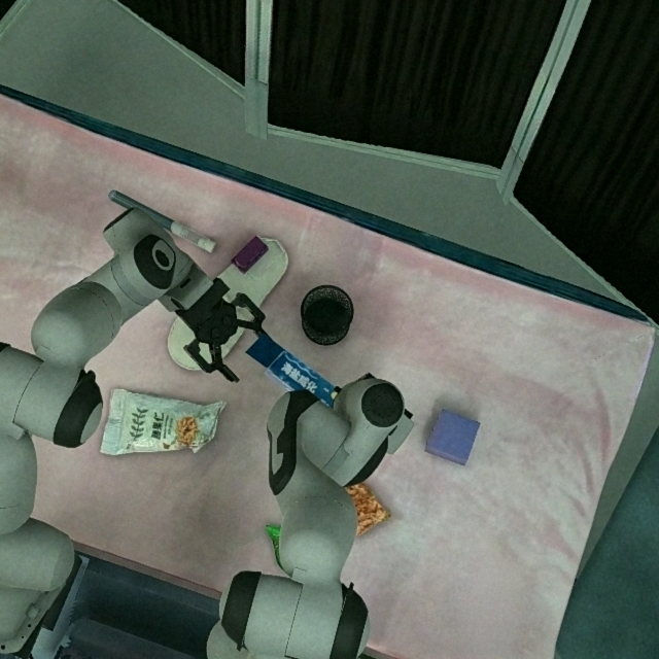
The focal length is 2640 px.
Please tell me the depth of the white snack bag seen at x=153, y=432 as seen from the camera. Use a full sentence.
Relative to the camera, the white snack bag seen at x=153, y=432 sits at a depth of 14.8 ft.
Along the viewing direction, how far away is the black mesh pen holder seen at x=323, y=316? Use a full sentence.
Along the camera's viewing axis, the black mesh pen holder seen at x=323, y=316 is 15.1 ft out.
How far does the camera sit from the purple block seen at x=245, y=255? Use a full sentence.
The distance between the lens and the purple block seen at x=245, y=255 is 15.0 ft.
